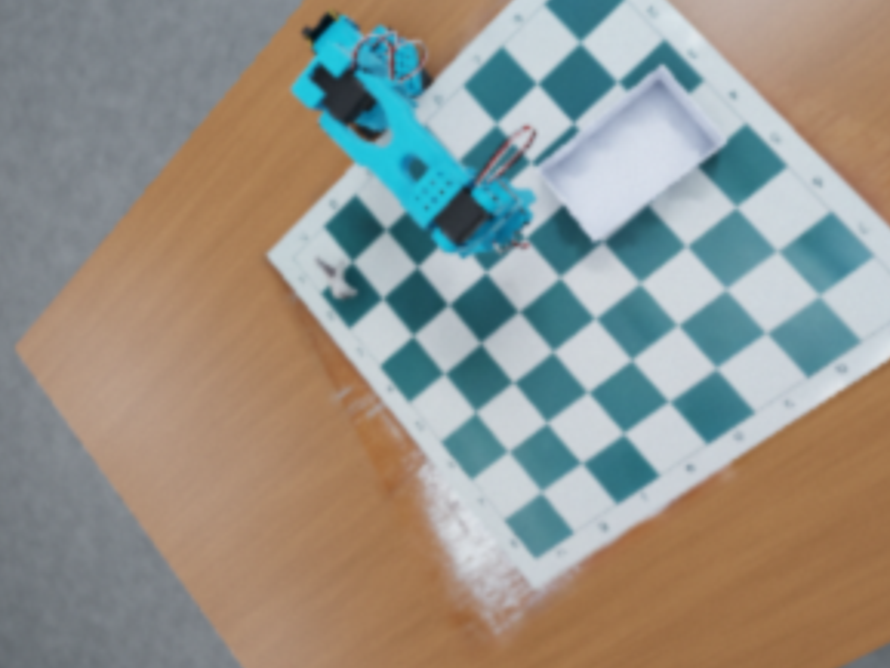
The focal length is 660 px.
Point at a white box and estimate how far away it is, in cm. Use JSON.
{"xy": [635, 136], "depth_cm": 67.3}
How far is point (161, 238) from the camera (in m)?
0.886
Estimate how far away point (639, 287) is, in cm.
69.0
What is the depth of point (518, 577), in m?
0.771
